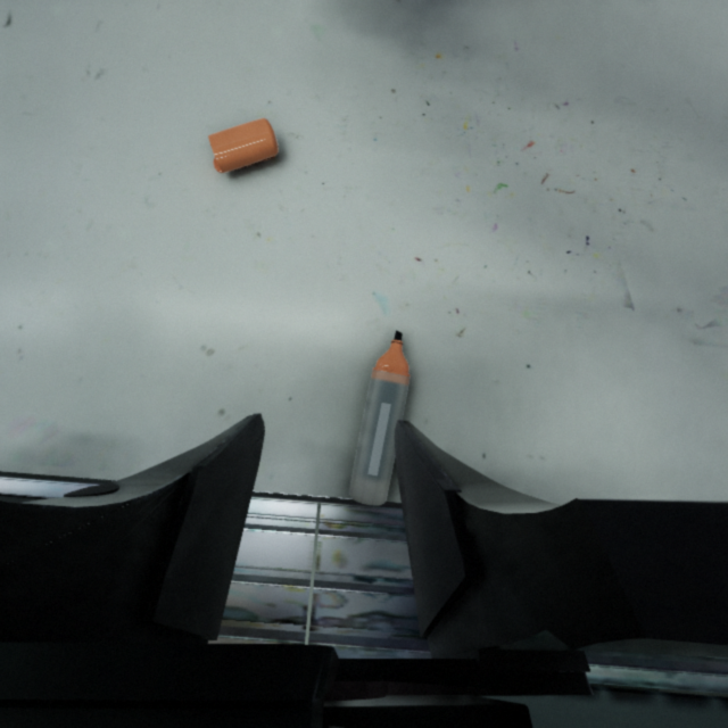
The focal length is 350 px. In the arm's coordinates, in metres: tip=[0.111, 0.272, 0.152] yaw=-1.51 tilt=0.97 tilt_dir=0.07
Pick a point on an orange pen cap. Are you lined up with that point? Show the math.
Orange pen cap: at (243, 151)
Where the gripper would land, going straight down: (338, 409)
Error right in the picture ≈ -0.064 m
Error up in the picture ≈ 0.163 m
Picture right, in the arm's axes = (cos(yaw), sin(yaw)) = (cos(-1.51), sin(-1.51)) = (0.061, -0.998)
Picture up, in the arm's axes = (-sin(yaw), cos(yaw)) = (0.998, 0.061)
Move = error right × picture right + error up × picture up = -0.064 × (0.061, -0.998) + 0.163 × (0.998, 0.061) = (0.159, 0.074) m
New position = tip + move = (0.111, 0.272) + (0.159, 0.074) = (0.270, 0.346) m
Distance to move = √(0.159² + 0.074²) = 0.175 m
Lined up (within 0.02 m)? 0.175 ≥ 0.02, so no
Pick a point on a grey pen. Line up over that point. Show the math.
Grey pen: at (369, 465)
Where the gripper would land, going straight down: (338, 409)
Error right in the picture ≈ 0.019 m
Error up in the picture ≈ -0.031 m
Picture right, in the arm's axes = (cos(yaw), sin(yaw)) = (cos(-1.51), sin(-1.51)) = (0.061, -0.998)
Picture up, in the arm's axes = (-sin(yaw), cos(yaw)) = (0.998, 0.061)
Move = error right × picture right + error up × picture up = 0.019 × (0.061, -0.998) + (-0.031) × (0.998, 0.061) = (-0.030, -0.021) m
New position = tip + move = (0.111, 0.272) + (-0.030, -0.021) = (0.081, 0.251) m
Distance to move = √((-0.030)² + (-0.021)²) = 0.037 m
Already lined up (within 0.02 m)? 0.037 ≥ 0.02, so no
